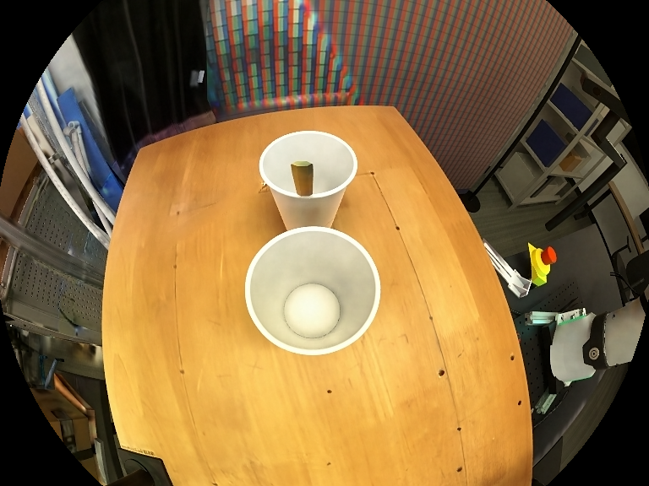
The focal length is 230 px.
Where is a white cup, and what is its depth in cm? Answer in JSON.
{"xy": [335, 284], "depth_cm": 22.7}
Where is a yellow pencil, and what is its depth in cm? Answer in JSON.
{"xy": [302, 179], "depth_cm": 13.3}
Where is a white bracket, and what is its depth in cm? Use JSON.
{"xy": [519, 286], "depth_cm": 37.9}
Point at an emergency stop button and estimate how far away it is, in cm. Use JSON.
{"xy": [543, 265], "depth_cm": 34.7}
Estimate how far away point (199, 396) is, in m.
0.187
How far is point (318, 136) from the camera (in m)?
0.216
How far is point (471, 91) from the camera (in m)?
0.635
